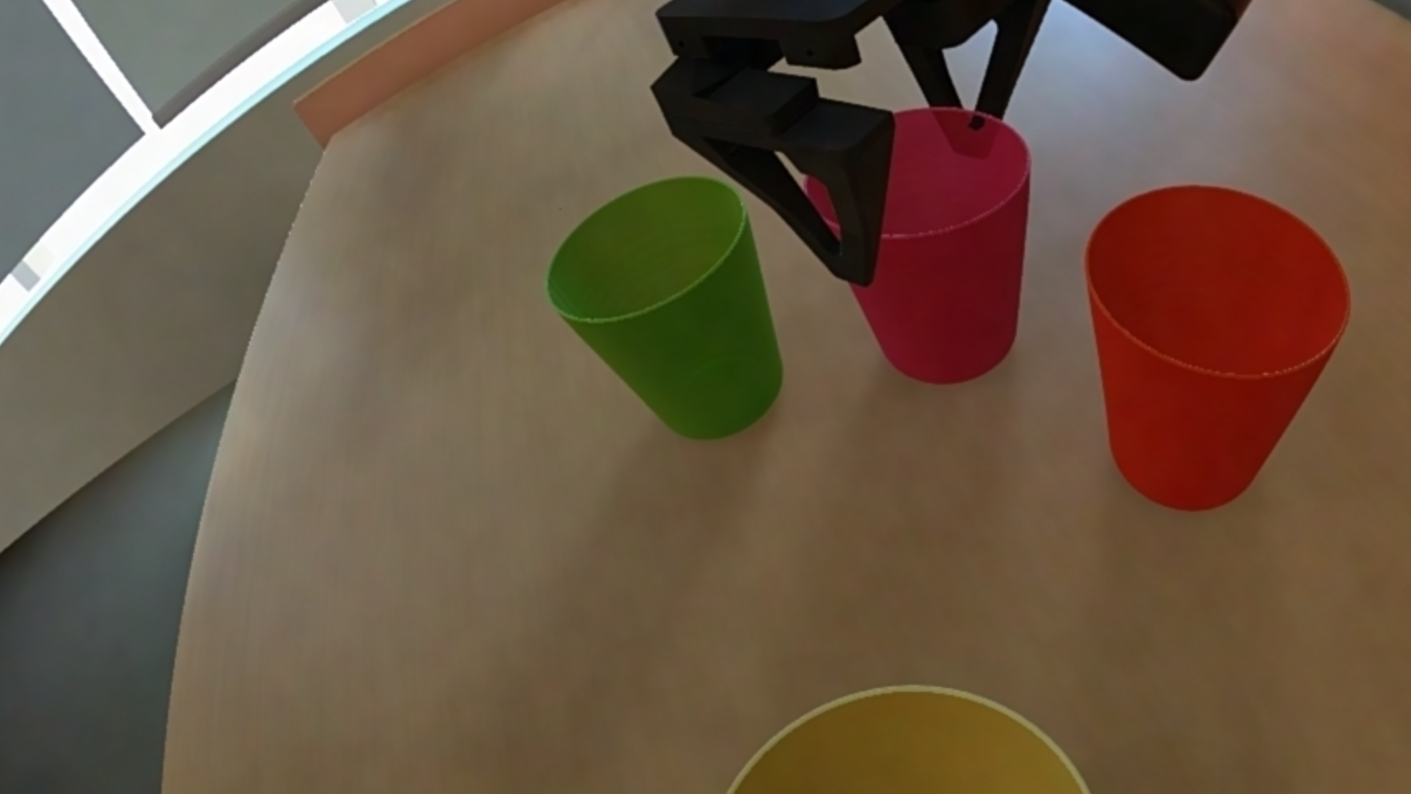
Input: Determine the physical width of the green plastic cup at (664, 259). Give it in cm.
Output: About 6.8 centimeters
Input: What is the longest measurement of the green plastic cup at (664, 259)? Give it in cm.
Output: About 10.2 centimeters
